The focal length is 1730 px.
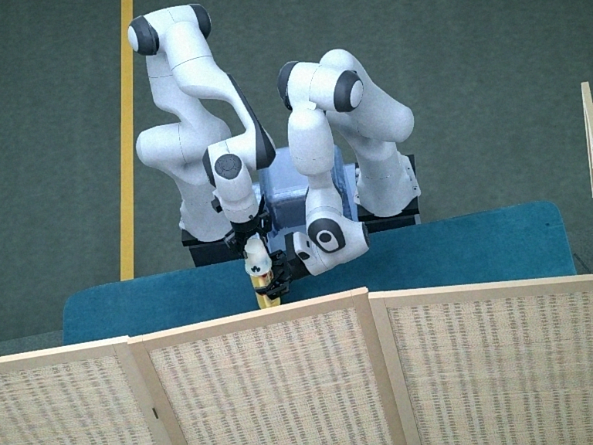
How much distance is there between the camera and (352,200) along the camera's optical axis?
518.1cm

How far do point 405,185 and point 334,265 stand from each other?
366mm

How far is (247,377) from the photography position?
3550mm

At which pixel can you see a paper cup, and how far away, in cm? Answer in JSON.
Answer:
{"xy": [258, 253], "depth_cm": 446.7}

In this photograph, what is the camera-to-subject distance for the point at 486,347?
3.492 metres

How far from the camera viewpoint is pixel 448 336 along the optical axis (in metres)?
3.467

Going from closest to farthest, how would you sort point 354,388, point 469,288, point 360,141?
point 469,288 → point 354,388 → point 360,141

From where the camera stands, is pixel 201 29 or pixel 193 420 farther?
pixel 201 29

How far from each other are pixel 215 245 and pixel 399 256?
1.748 feet

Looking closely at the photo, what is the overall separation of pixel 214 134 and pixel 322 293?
20.49 inches

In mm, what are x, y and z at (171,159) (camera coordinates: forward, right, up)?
(4595, -331, 167)

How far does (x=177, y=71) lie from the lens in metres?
4.337

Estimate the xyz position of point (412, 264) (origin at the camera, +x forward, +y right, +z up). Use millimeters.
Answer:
(4657, 313, -113)

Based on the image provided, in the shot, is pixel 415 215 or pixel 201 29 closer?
pixel 201 29

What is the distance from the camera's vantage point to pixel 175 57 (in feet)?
14.223

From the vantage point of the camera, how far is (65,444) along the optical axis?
144.95 inches

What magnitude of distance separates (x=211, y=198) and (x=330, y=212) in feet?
1.452

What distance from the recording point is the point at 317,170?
427.7 centimetres
